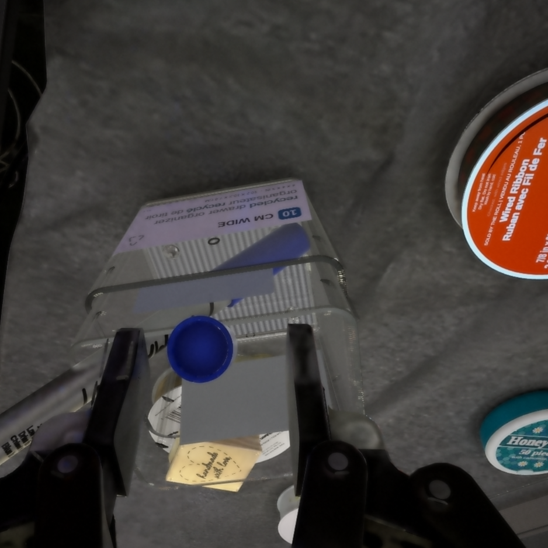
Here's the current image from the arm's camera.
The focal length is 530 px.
Along the gripper's pointing direction, would the clear box at (228, 221) lie beyond a 19 centimetres advance?
Nope.
Would you say point (297, 17) is left or right of the gripper?
right
In the left-right direction, how far is point (443, 171) from the fingers?
Estimate: 10.3 centimetres to the right.
How far left or right of the fingertips is point (21, 268)?
I'd say 11.6 centimetres to the left.
After a 20 centimetres push forward along its pointing axis, is the end effector still shy of point (21, 268)?
Nope.
tcp to point (297, 17) along the approach axis, how far
Roughly 11.7 centimetres ahead of the tips.
